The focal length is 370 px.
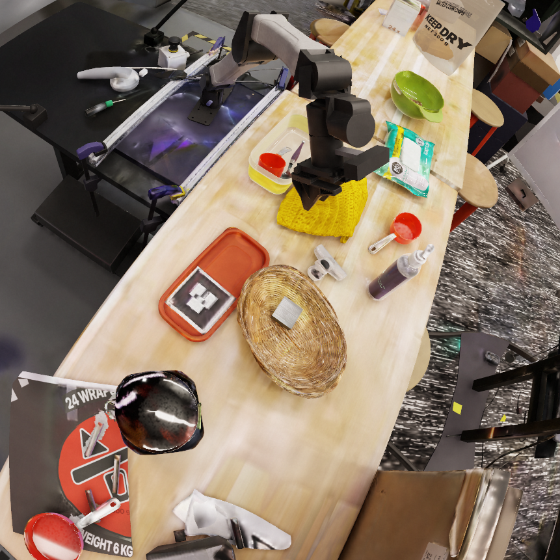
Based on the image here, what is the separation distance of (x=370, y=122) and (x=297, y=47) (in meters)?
0.175

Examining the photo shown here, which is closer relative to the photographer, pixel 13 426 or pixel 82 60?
pixel 13 426

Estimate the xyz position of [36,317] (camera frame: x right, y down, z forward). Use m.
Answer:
(-1.127, 0.202, 1.452)

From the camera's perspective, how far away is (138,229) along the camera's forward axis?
1547mm

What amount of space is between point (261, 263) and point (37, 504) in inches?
25.03

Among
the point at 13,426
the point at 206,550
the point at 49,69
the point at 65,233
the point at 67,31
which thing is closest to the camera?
the point at 206,550

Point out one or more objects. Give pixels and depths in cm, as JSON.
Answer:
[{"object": "translucent plastic bag", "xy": [447, 51], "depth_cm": 117.4}, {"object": "light grey clip", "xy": [330, 266], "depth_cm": 73.7}, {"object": "black canister", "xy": [141, 415], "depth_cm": 42.1}, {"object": "red round container", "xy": [43, 544], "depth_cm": 41.7}, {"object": "brown wicker basket", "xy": [305, 363], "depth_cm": 66.5}, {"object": "red tray", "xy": [188, 296], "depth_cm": 67.4}]

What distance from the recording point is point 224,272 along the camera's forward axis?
71.1cm

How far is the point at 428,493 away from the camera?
1.309ft

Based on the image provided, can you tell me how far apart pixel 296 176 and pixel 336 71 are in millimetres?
196

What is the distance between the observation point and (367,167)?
20.76 inches

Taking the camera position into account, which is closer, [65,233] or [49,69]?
[49,69]

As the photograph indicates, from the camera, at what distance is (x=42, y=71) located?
89.5 centimetres

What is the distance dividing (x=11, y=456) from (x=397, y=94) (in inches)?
51.52

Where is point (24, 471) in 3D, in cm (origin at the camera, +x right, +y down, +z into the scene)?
(-44.2, 34.1, 47.4)

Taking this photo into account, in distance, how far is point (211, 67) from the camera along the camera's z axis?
82.9 centimetres

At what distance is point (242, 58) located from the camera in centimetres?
64.2

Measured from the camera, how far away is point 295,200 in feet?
2.596
